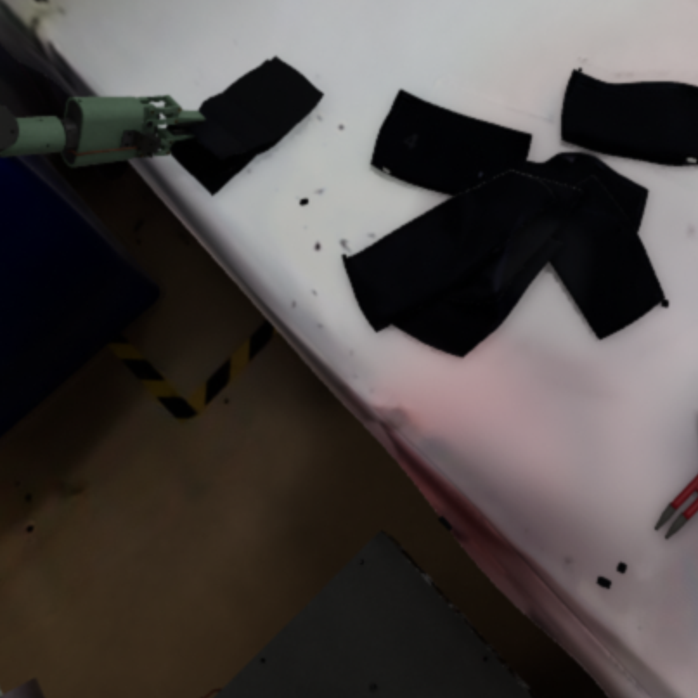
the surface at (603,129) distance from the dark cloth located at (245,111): 22 inches
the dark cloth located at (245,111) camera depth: 46 inches
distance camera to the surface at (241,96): 47 inches
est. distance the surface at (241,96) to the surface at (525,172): 19 inches
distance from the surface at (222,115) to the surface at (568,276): 24 inches
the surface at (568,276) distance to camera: 39 inches
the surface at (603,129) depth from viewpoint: 42 inches
